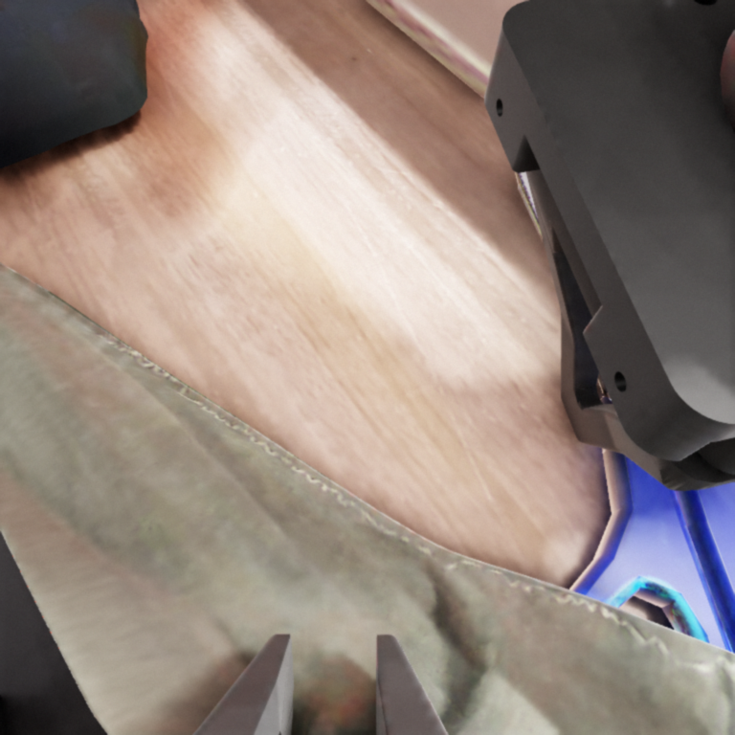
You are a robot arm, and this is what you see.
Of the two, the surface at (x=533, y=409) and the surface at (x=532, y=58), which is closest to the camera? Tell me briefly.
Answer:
The surface at (x=532, y=58) is in front.
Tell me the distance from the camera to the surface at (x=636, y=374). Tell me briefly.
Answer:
The camera is 0.072 m from the surface at (x=636, y=374).
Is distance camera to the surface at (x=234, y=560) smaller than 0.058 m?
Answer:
nope
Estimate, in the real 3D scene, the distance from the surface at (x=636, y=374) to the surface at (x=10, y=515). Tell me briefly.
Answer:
roughly 0.126 m
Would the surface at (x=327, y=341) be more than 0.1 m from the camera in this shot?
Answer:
yep
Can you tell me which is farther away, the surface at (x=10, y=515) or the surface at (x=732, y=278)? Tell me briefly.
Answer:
The more distant is the surface at (x=10, y=515).
